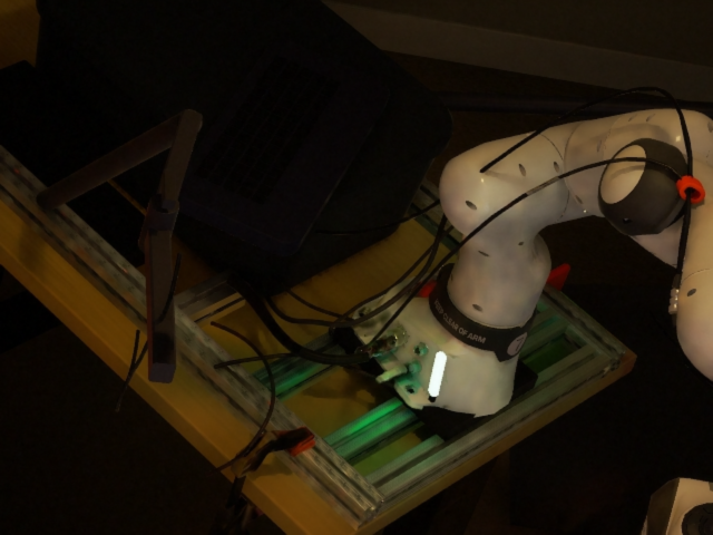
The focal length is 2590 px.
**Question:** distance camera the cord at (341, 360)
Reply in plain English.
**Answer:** I'd say 3.14 m.

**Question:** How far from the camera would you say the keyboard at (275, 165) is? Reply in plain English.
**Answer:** The camera is 3.17 m from the keyboard at (275, 165).

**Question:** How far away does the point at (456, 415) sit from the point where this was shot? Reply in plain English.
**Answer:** It's roughly 3.17 m from the lens.

